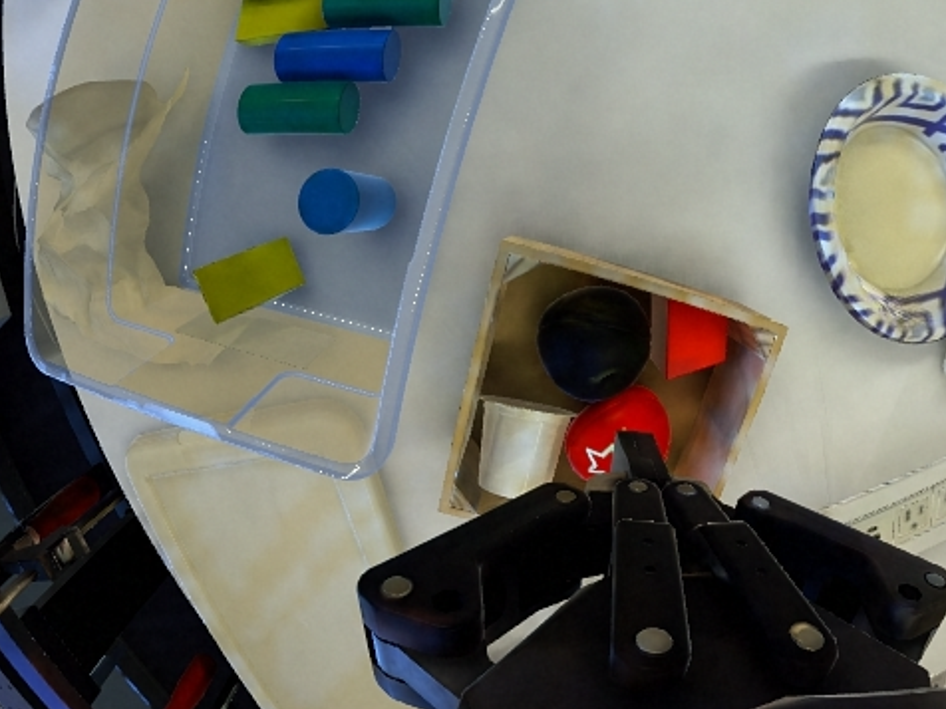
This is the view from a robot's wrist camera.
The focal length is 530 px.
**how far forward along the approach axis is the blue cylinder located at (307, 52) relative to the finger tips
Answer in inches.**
3.6in

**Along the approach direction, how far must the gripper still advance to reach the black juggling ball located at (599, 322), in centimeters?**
7.1cm

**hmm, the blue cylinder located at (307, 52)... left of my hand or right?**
Left

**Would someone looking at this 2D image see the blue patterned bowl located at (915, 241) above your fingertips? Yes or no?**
Yes

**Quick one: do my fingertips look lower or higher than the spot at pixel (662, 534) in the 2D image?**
Higher

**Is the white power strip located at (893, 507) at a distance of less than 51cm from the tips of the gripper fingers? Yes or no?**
Yes

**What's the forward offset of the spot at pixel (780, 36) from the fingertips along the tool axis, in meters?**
0.123m

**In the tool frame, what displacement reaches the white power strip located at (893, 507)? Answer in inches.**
Right 8.7in, then down 4.1in, then forward 4.7in

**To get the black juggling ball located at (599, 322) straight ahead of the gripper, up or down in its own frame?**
Up

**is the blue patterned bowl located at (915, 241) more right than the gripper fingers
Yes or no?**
Yes

